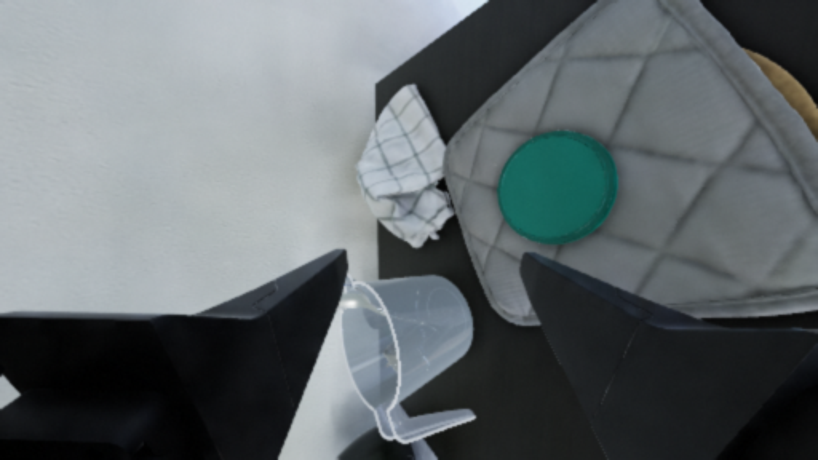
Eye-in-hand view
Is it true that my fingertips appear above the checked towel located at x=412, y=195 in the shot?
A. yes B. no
B. no

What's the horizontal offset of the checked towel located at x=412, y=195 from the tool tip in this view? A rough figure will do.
1cm to the left

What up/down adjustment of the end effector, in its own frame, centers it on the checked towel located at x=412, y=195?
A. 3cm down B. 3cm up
A. 3cm down

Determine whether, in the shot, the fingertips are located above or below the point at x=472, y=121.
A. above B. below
B. below

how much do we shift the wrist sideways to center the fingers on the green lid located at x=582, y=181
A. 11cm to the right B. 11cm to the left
A. 11cm to the right

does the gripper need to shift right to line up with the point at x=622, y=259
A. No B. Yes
B. Yes

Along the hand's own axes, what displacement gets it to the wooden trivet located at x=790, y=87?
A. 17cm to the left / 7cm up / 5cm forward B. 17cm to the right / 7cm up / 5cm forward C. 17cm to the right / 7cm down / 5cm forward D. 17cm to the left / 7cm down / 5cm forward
B. 17cm to the right / 7cm up / 5cm forward

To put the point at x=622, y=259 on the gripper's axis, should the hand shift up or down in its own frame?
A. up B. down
B. down

